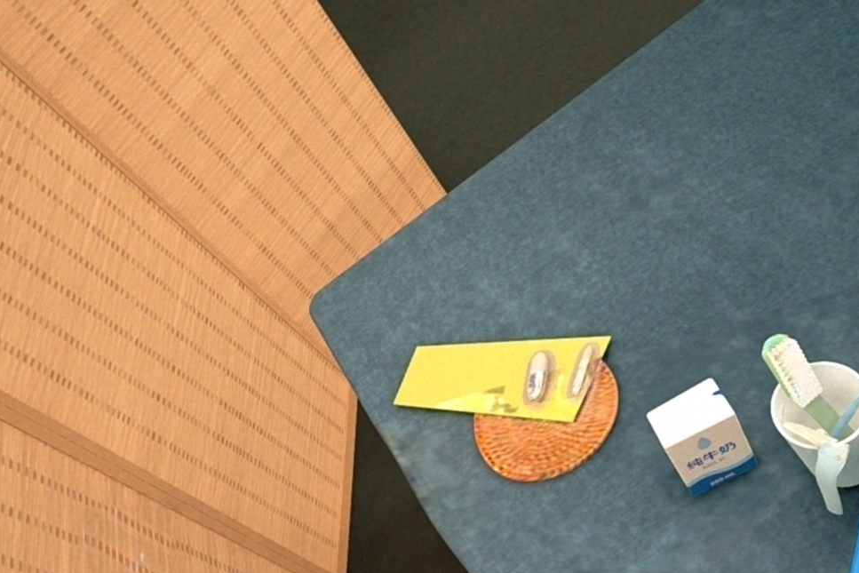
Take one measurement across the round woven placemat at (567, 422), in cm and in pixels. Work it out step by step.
True size ≈ 15.0 cm
Endpoints: (483, 457), (618, 401)
Apparent size = √((618 - 483)² + (457 - 401)²) = 146 px
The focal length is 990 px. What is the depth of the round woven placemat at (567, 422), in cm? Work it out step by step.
Distance from the camera = focal length × true size / apparent size = 990 × 15.0 / 146 = 101.7 cm
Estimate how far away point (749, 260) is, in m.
1.033
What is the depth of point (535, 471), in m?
0.980
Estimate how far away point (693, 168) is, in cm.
113.1
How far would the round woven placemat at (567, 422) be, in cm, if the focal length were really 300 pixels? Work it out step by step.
Distance from the camera = focal length × true size / apparent size = 300 × 15.0 / 146 = 30.8 cm
